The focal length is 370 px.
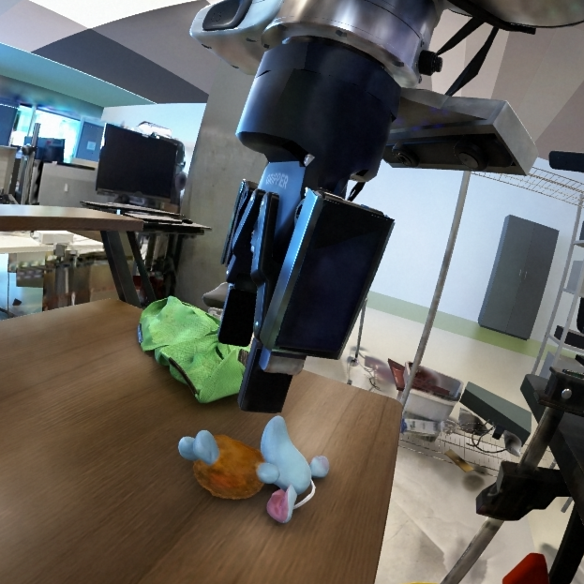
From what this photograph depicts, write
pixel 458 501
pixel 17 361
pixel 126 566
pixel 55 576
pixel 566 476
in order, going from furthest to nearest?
pixel 458 501 > pixel 17 361 > pixel 566 476 > pixel 126 566 > pixel 55 576

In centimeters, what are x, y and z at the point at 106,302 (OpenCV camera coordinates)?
(-27.9, 1.4, 50.6)

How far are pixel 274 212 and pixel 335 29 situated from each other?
0.086 meters

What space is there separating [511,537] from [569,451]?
1.261 metres

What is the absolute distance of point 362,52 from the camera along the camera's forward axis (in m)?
0.139

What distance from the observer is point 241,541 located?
17.2 centimetres

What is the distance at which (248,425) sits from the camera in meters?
0.296

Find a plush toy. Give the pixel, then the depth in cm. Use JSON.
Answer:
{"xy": [220, 461], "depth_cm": 19.5}

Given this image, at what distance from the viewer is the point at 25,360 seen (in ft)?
0.941

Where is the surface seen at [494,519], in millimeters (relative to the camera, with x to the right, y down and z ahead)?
(168, 193, 235)

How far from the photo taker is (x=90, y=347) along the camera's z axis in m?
0.356

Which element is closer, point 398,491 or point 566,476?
point 566,476

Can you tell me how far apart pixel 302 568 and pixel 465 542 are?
3.966 ft

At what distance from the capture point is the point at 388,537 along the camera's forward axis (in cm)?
96.9

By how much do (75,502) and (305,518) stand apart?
0.460 feet

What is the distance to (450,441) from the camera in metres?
1.669

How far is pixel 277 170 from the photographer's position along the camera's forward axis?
183mm

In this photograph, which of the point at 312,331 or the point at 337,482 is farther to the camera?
the point at 337,482
